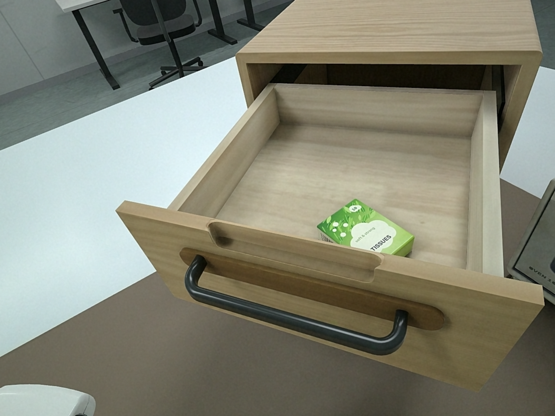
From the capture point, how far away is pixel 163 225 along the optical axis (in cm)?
27.7

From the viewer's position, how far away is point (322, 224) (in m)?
0.34

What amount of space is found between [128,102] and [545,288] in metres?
1.25

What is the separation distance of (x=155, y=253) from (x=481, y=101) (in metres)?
0.39

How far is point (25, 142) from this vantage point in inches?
43.74

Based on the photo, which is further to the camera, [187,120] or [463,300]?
[187,120]

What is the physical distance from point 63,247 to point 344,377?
620 millimetres

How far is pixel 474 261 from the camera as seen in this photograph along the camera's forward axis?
27.6cm

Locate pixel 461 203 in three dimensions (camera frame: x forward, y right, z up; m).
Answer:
(0.361, 0.192, 0.005)

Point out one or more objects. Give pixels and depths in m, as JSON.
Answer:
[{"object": "wooden drawer cabinet", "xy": [407, 114], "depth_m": 0.445}]

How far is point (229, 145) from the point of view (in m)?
0.40

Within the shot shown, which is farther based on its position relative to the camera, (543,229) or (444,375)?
(543,229)

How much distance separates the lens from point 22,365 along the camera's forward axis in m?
0.55

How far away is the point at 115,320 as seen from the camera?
578 millimetres

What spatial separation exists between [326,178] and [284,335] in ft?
0.81

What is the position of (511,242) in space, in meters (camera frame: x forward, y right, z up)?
(0.564, 0.381, -0.056)

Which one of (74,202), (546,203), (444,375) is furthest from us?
(74,202)

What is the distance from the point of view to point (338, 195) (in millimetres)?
397
